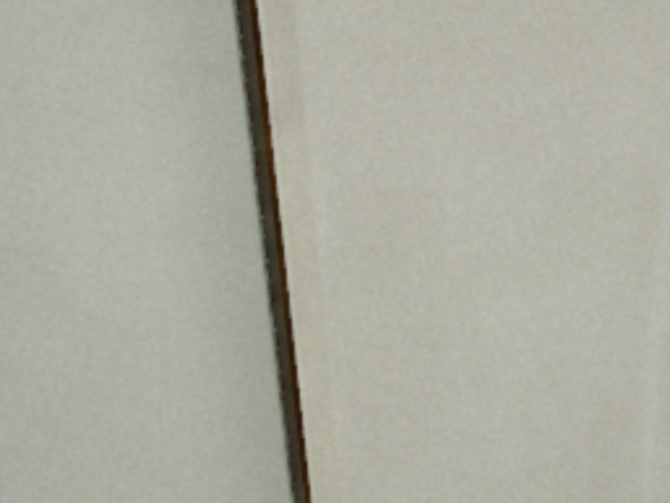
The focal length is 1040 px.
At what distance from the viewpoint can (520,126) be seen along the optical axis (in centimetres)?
12.7

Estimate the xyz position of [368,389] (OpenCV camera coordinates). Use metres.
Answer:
(0.005, 0.018, 0.138)

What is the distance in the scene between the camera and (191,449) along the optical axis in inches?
5.51

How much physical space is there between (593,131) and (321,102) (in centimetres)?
3.4

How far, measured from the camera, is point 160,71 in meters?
0.124

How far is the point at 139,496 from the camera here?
142 mm

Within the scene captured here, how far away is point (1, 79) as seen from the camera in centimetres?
12.4

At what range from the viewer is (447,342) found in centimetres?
13.6

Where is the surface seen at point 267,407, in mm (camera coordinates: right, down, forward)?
(-9, 21, 138)

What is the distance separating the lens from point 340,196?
12.9cm

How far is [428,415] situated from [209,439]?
0.029m

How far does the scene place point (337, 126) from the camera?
12.6cm

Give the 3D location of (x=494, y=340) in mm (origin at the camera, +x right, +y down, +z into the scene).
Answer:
(21, 12, 136)

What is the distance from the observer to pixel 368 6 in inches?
4.79
